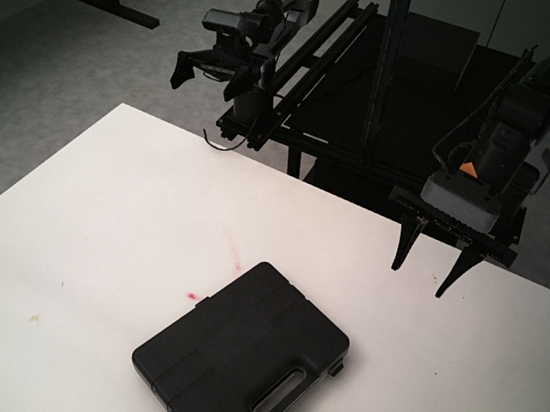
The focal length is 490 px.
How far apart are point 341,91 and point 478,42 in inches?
49.83

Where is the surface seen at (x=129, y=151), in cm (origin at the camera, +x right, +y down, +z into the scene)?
(-32.0, -12.0, 110.5)

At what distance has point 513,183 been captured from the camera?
0.888 meters

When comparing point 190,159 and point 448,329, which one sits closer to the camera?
point 448,329

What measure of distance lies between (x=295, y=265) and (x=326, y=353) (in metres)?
0.211

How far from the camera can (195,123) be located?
234.1cm

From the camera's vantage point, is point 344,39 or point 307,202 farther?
point 344,39

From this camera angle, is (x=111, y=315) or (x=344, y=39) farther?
(x=344, y=39)

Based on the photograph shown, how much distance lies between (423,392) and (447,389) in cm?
4.0

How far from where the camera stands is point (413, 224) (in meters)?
0.569

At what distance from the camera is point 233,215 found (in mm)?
991

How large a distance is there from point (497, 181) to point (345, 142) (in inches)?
26.34

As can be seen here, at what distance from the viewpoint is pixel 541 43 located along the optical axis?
206.3 centimetres

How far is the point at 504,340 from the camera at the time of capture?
0.819 m

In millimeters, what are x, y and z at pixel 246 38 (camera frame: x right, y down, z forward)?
(-54, -328, 959)

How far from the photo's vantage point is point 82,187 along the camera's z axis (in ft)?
3.379

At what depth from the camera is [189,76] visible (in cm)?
94.9
